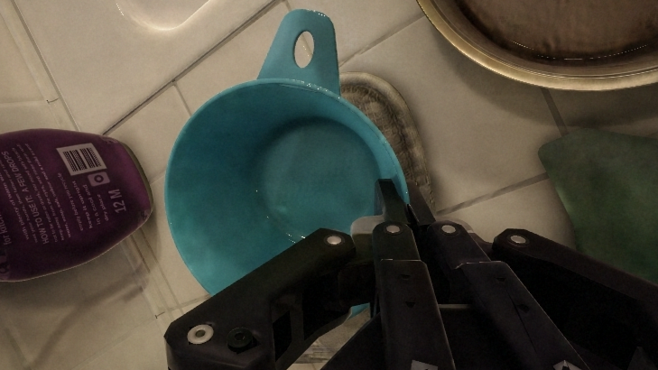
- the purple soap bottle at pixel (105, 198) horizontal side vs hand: left
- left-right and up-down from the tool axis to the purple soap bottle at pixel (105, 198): left by 19 cm; down by 7 cm
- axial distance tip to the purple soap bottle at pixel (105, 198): 14 cm
